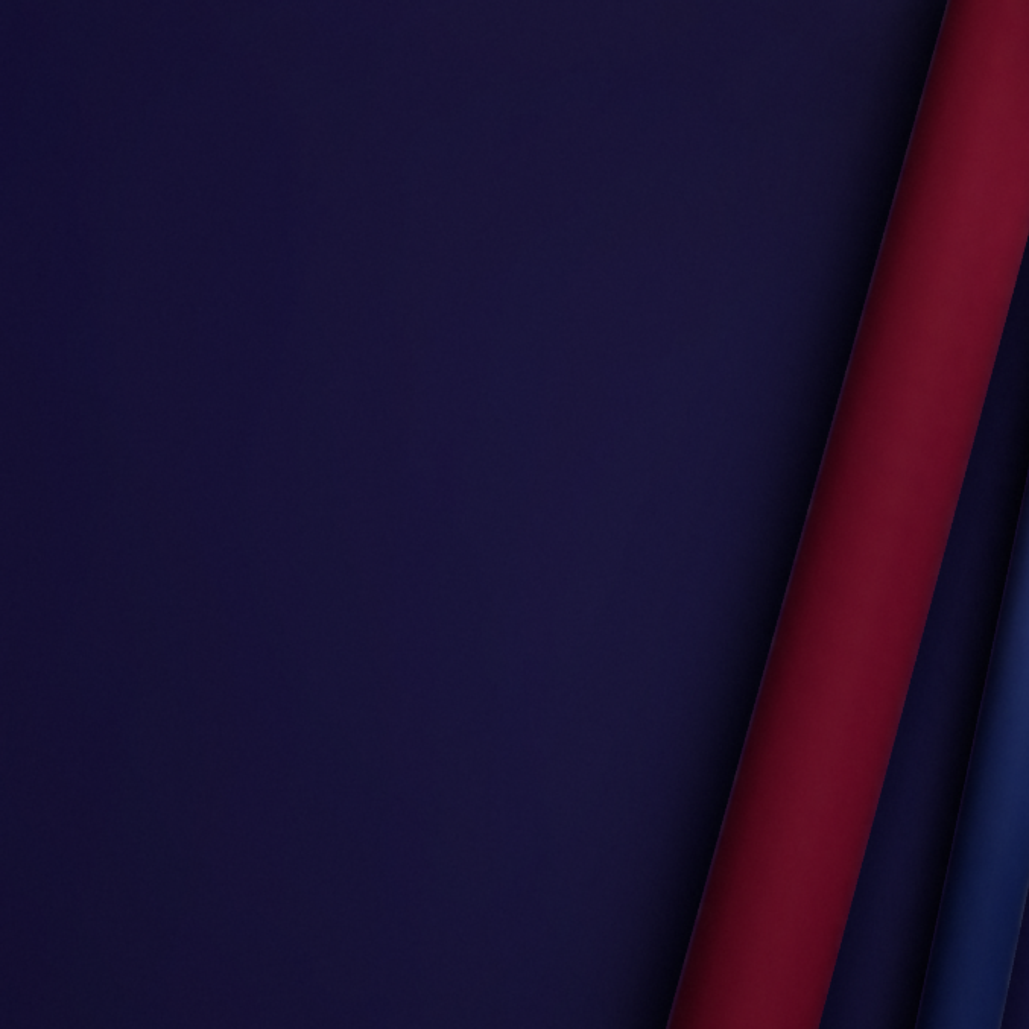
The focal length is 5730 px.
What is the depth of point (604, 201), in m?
0.580
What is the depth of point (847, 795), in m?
0.544
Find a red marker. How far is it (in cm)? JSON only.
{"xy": [911, 441], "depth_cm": 55.5}
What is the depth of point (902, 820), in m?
0.557
